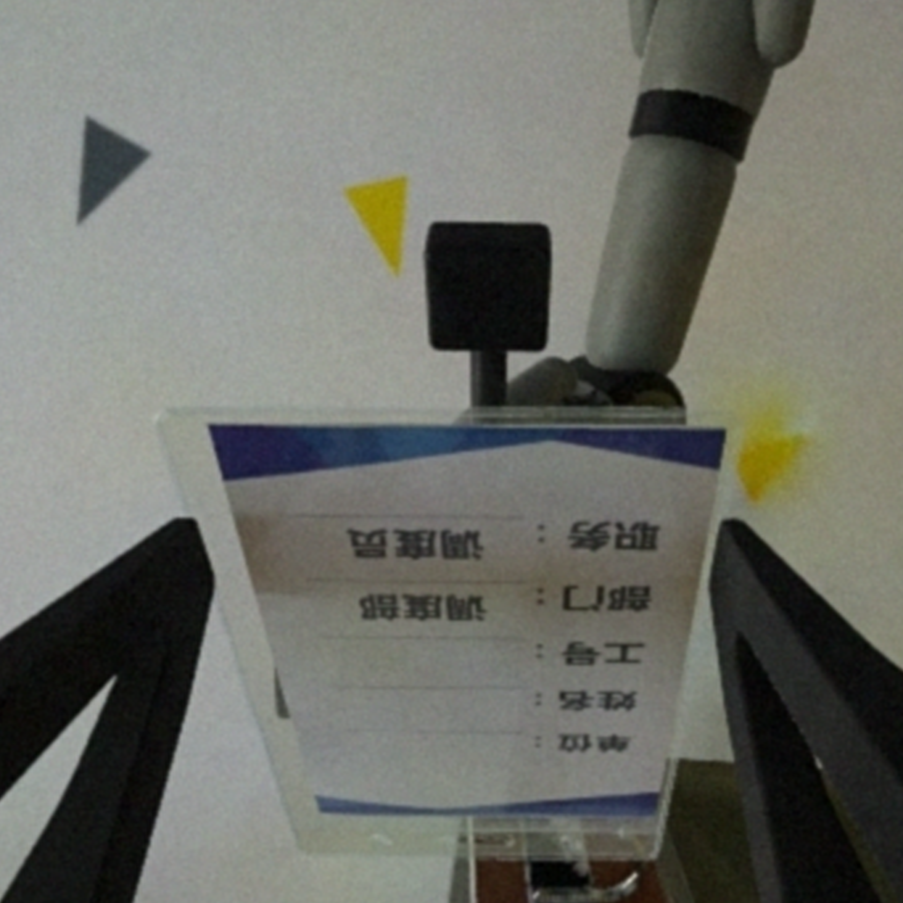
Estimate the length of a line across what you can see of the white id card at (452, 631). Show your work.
Actual span ≈ 7.5 cm
Edge pixels: (224, 630), (702, 634)
Span in pixels = √((702 - 224)² + (634 - 630)²) = 478 px
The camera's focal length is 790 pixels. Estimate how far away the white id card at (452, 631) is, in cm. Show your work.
Distance from the camera = focal length × actual span / span in pixels = 790 × 7.5 / 478 = 12.4 cm
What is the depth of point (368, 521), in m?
0.109
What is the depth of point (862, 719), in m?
0.068
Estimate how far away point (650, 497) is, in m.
0.106
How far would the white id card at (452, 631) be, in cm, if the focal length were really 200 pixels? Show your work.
Distance from the camera = focal length × actual span / span in pixels = 200 × 7.5 / 478 = 3.1 cm
